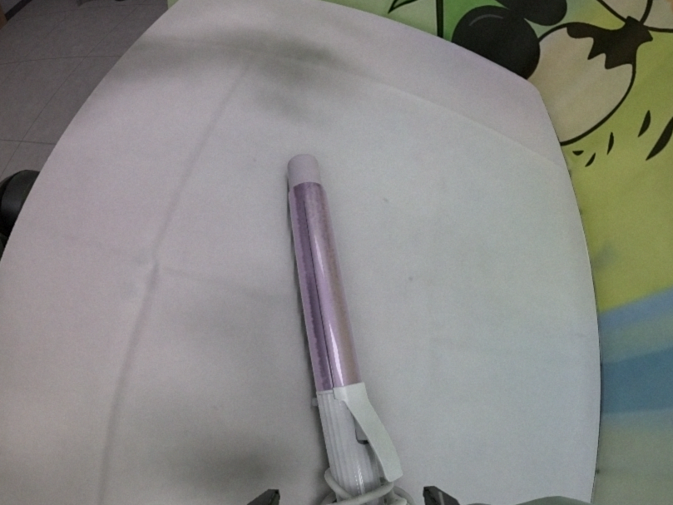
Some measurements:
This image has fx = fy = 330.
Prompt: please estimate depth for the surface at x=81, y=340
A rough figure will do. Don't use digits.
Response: Eighteen centimetres.

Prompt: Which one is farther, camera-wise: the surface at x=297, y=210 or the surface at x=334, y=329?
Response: The surface at x=297, y=210.

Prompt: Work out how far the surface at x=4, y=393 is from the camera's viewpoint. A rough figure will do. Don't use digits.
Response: Fourteen centimetres.

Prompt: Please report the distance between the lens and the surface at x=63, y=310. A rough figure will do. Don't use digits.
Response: Eighteen centimetres.

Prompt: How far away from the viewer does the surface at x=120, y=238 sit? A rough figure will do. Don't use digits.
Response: Twenty-one centimetres.

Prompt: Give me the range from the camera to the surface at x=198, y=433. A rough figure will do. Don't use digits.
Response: Eighteen centimetres.

